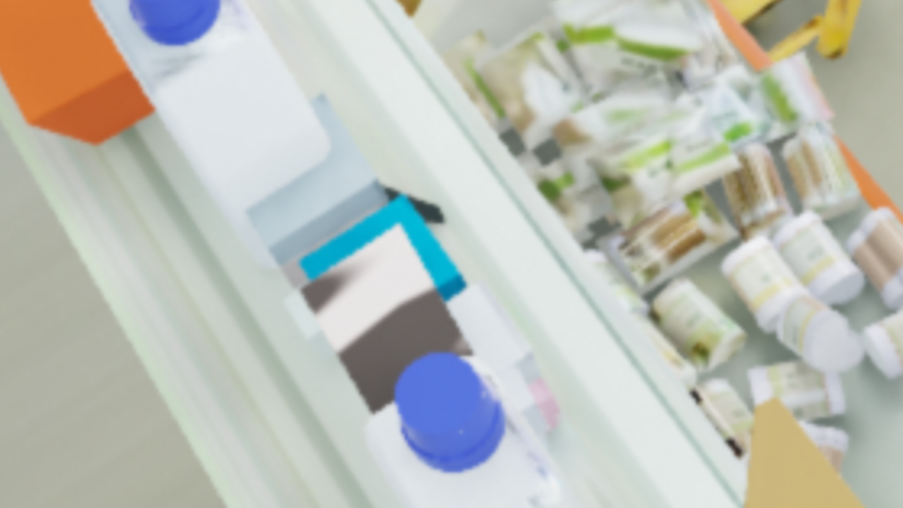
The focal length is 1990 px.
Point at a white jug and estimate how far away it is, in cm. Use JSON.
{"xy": [160, 24], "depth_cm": 131.6}
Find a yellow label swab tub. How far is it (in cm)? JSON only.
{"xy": [891, 347], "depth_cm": 170.3}
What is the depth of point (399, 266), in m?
1.335
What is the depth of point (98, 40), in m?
1.502
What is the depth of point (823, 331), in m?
1.669
